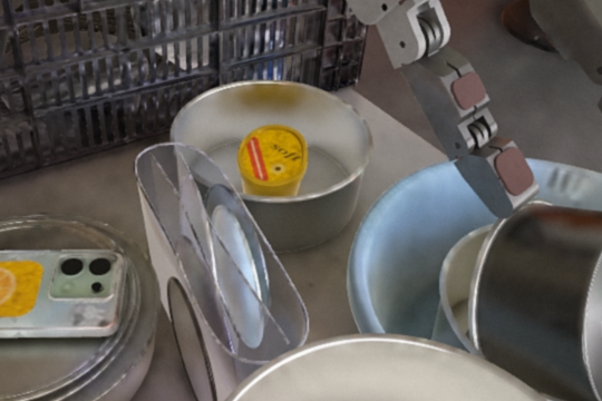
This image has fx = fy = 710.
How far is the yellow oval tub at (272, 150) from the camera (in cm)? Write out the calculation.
True size: about 6.8 cm
Edges: (237, 160), (307, 160)
Apparent size = 307 - 237 = 70 px
Depth = focal length * true size / apparent size = 710 * 6.8 / 70 = 69.0 cm
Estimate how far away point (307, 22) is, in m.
0.794
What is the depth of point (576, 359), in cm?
43.4
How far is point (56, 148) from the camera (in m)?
0.753
